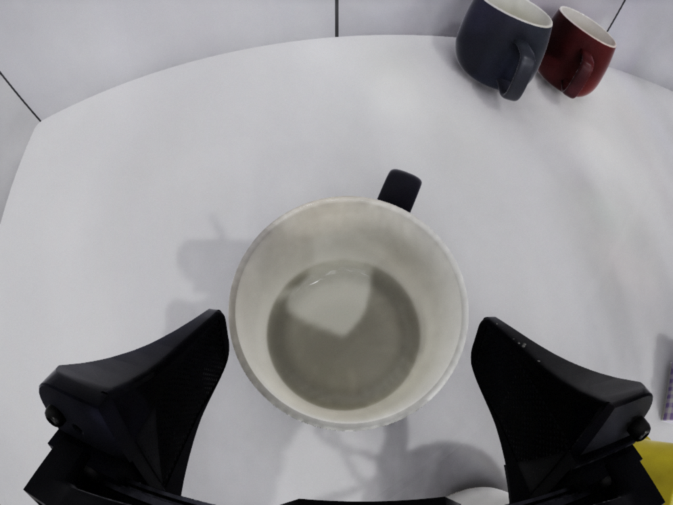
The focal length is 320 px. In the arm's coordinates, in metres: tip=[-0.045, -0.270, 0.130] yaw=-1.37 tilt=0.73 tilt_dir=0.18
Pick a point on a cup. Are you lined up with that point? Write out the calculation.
Cup: pixel (361, 329)
Going straight down, the gripper lands at: (346, 348)
Error right in the image ≈ 0.009 m
Error up in the image ≈ 0.011 m
Image right, in the arm's axes = (cos(yaw), sin(yaw)) = (cos(-1.37), sin(-1.37)) = (0.199, -0.980)
Image up, in the arm's axes = (-sin(yaw), cos(yaw)) = (0.980, 0.199)
Move = error right × image right + error up × image up = 0.009 × (0.199, -0.980) + 0.011 × (0.980, 0.199) = (0.013, -0.007) m
Target = tip + move = (-0.045, -0.270) + (0.013, -0.007) = (-0.032, -0.277) m
Distance to move = √(0.013² + (-0.007)²) = 0.015 m
Lined up (within 0.02 m)? 0.015 < 0.02, so yes
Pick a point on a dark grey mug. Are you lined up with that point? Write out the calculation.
Dark grey mug: pixel (494, 27)
Going straight down, the gripper lands at: (346, 348)
Error right in the image ≈ 0.123 m
Error up in the image ≈ 0.250 m
Image right, in the arm's axes = (cos(yaw), sin(yaw)) = (cos(-1.37), sin(-1.37)) = (0.199, -0.980)
Image up, in the arm's axes = (-sin(yaw), cos(yaw)) = (0.980, 0.199)
Move = error right × image right + error up × image up = 0.123 × (0.199, -0.980) + 0.250 × (0.980, 0.199) = (0.269, -0.071) m
Target = tip + move = (-0.045, -0.270) + (0.269, -0.071) = (0.224, -0.341) m
Distance to move = √(0.269² + (-0.071)²) = 0.278 m
Lined up (within 0.02 m)? 0.278 ≥ 0.02, so no
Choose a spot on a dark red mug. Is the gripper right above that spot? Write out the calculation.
Dark red mug: pixel (565, 66)
Going straight down, the gripper lands at: (346, 348)
Error right in the image ≈ 0.235 m
Error up in the image ≈ 0.275 m
Image right, in the arm's axes = (cos(yaw), sin(yaw)) = (cos(-1.37), sin(-1.37)) = (0.199, -0.980)
Image up, in the arm's axes = (-sin(yaw), cos(yaw)) = (0.980, 0.199)
Move = error right × image right + error up × image up = 0.235 × (0.199, -0.980) + 0.275 × (0.980, 0.199) = (0.316, -0.176) m
Target = tip + move = (-0.045, -0.270) + (0.316, -0.176) = (0.271, -0.446) m
Distance to move = √(0.316² + (-0.176)²) = 0.362 m
Lined up (within 0.02 m)? 0.362 ≥ 0.02, so no
